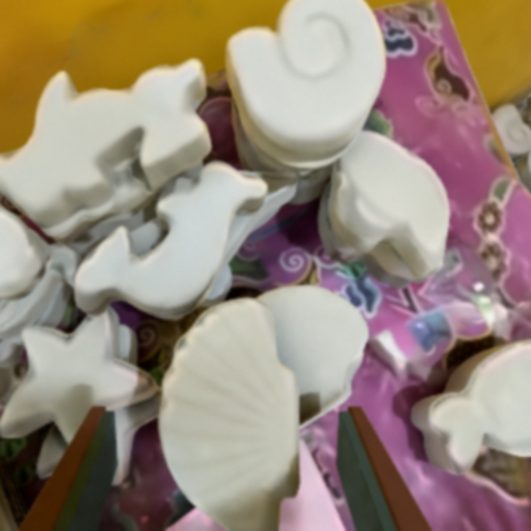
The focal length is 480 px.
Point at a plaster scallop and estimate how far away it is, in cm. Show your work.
Pixel: (240, 375)
Opposite edges: (157, 416), (299, 413)
Span in the image = √((299 - 157)² + (416 - 413)²) = 142 px
Physical span ≈ 4.5 cm
Distance from the camera = focal length × physical span / span in the image = 480 × 4.5 / 142 = 15.2 cm
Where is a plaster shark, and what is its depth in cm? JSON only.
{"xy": [164, 98], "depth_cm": 19.7}
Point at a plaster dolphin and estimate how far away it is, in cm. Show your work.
Pixel: (158, 271)
Opposite edges: (121, 300), (255, 176)
Span in the image = √((255 - 121)² + (300 - 176)²) = 183 px
Physical span ≈ 7.6 cm
Distance from the camera = focal length × physical span / span in the image = 480 × 7.6 / 183 = 19.9 cm
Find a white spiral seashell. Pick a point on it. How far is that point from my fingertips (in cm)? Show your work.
Where the fingertips would meet: at (227, 421), depth ≈ 15.4 cm
White spiral seashell: at (303, 122), depth ≈ 19.2 cm
Ahead = object depth - fingertip depth = 19.2 - 15.4 = 3.8 cm
Right of the fingertips ≈ 3.0 cm
Down from the fingertips ≈ -10.4 cm
Straight-line distance = √(ahead² + right² + down²) = √(3.8² + 3.0² + (-10.4)²) = 11.5 cm
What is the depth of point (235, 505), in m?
0.140
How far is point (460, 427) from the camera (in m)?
0.196
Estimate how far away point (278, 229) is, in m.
0.260
